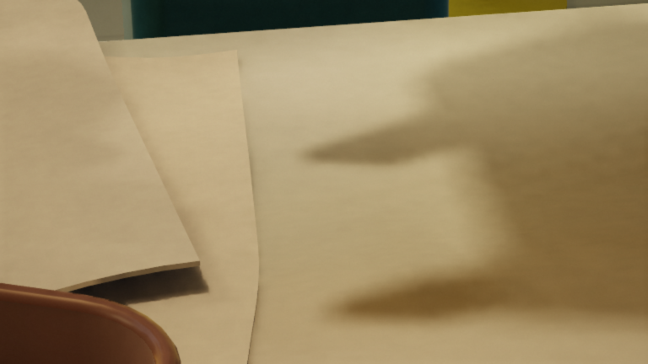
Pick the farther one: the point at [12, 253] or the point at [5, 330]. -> That would be the point at [12, 253].
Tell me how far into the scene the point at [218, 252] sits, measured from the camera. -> It's 428 millimetres away.
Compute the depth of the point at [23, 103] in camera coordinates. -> It's roughly 497 millimetres from the lens.
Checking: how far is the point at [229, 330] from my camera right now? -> It's 396 millimetres away.
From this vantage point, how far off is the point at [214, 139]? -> That's 483 millimetres.
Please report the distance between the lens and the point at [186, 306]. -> Around 406 millimetres.
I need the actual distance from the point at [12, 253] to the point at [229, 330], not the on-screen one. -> Approximately 55 millimetres.
